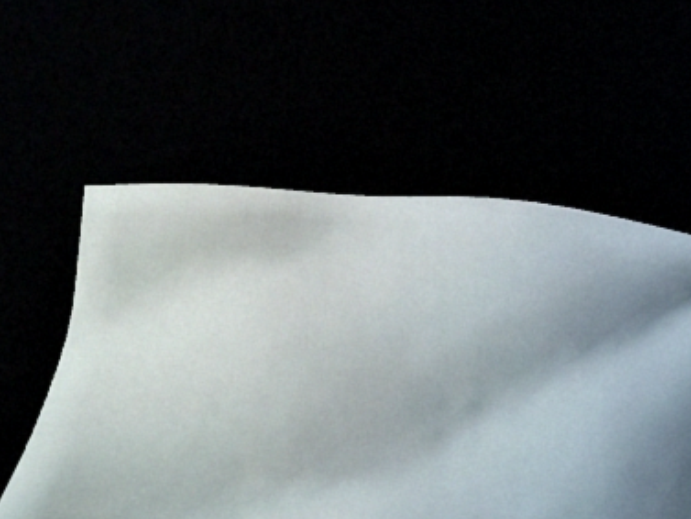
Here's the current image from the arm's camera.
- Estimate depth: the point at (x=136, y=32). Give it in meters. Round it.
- approx. 0.19 m
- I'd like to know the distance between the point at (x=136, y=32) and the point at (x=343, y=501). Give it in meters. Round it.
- approx. 0.05 m
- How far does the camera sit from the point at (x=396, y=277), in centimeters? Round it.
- approx. 19 cm
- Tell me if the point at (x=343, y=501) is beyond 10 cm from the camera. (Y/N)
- Y
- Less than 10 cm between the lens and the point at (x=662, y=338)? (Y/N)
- N
